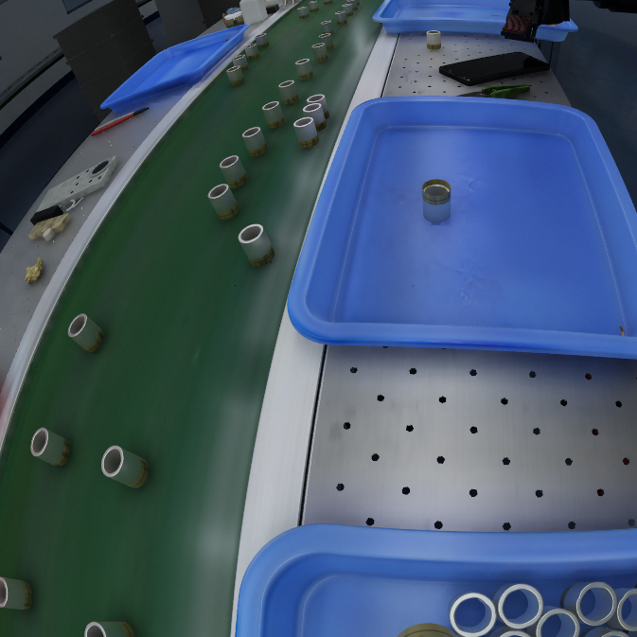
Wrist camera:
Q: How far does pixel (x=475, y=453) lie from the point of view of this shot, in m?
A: 0.227 m
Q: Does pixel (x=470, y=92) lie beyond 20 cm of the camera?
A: yes
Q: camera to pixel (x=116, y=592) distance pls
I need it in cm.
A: 24.0 cm
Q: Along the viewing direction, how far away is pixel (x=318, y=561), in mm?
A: 193 mm
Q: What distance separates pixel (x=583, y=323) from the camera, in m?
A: 0.255 m
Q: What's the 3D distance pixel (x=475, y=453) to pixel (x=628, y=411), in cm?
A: 11.0 cm
